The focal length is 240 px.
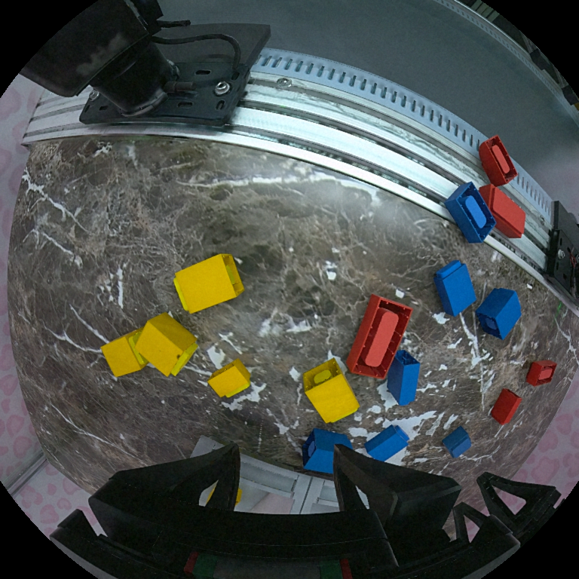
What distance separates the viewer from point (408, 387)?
17.3 cm

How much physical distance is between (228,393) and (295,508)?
0.452 feet

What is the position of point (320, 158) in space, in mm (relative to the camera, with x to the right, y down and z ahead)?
(25, -109, 178)

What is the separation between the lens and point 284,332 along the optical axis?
0.198 meters

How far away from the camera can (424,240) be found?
0.187 metres

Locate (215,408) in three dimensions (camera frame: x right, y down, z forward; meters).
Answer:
(-0.073, 0.118, 0.210)

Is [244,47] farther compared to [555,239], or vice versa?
[555,239]

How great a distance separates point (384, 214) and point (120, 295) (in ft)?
0.838

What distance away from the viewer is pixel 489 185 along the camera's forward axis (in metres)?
0.161

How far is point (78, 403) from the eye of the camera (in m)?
0.216

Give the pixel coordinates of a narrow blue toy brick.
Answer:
[402, 386]

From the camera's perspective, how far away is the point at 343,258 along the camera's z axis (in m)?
0.190

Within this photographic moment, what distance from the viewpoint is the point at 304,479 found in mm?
186

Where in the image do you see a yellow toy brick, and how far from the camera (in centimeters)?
(120, 349), 16.9 centimeters

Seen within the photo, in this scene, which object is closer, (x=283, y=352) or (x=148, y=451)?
(x=283, y=352)

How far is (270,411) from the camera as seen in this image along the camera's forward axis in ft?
0.688

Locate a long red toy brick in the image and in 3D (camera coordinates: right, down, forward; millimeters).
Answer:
(381, 313), at (73, 19, 178)

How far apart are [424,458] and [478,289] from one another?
22.7 centimetres

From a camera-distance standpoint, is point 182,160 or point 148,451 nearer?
point 182,160

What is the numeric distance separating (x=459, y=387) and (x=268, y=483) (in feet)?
0.754
